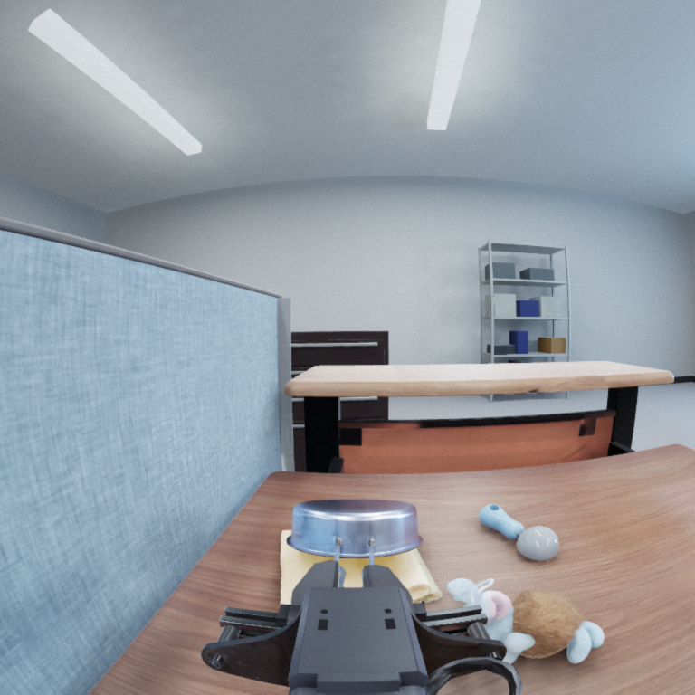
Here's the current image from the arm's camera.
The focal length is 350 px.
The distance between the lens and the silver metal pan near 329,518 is 19.9 cm.
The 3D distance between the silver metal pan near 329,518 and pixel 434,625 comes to 11.0 cm.
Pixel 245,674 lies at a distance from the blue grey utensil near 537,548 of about 22.5 cm.
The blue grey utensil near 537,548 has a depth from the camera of 21.1 cm.
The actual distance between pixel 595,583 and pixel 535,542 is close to 6.1 cm.
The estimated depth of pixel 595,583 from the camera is 16.7 cm.
